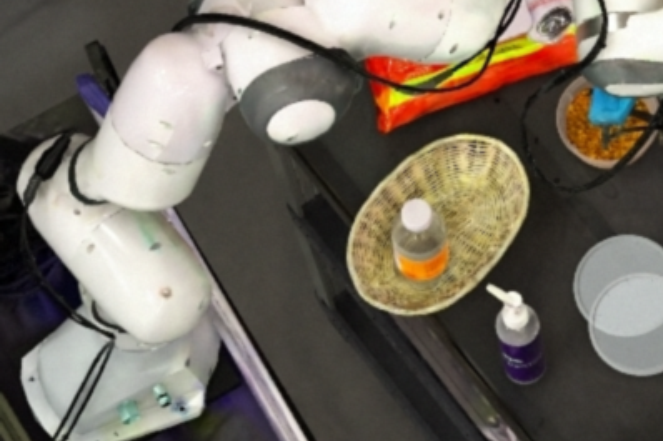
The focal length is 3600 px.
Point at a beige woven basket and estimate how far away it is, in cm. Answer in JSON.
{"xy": [508, 227], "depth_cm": 402.5}
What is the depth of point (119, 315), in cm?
366.7
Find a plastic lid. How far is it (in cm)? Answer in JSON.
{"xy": [623, 333], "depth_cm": 400.1}
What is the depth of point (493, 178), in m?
4.07
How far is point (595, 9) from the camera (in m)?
3.70
